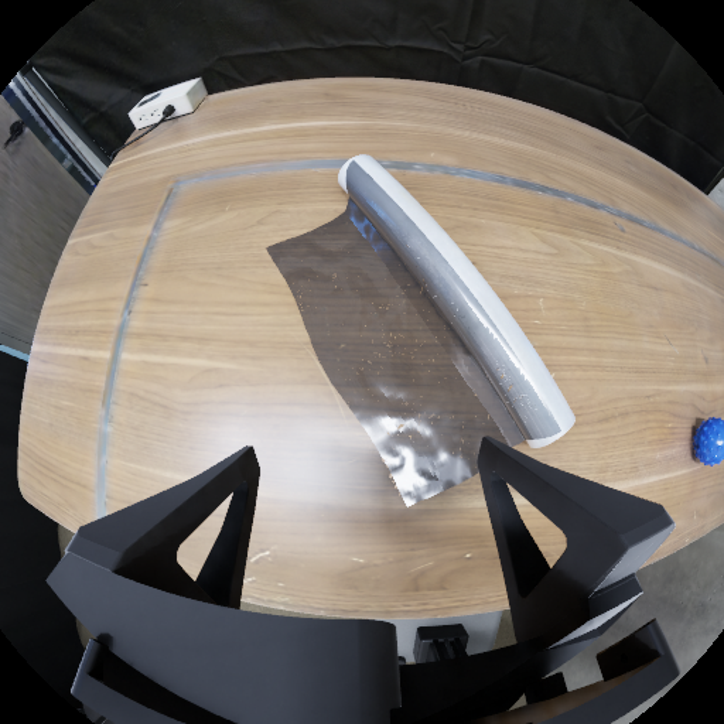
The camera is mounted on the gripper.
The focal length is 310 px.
[INFO] the white box at x=143, y=112 depth: 0.331 m
[INFO] depth to point x=678, y=495: 0.212 m
[INFO] lens-to-point x=415, y=40 distance: 0.292 m
[INFO] point x=528, y=543 camera depth: 0.083 m
[INFO] lens-to-point x=78, y=484 distance: 0.226 m
[INFO] point x=118, y=448 camera range: 0.237 m
[INFO] estimated depth of point x=419, y=38: 0.289 m
[INFO] Euclidean point x=78, y=484–the white box at x=143, y=112: 0.607 m
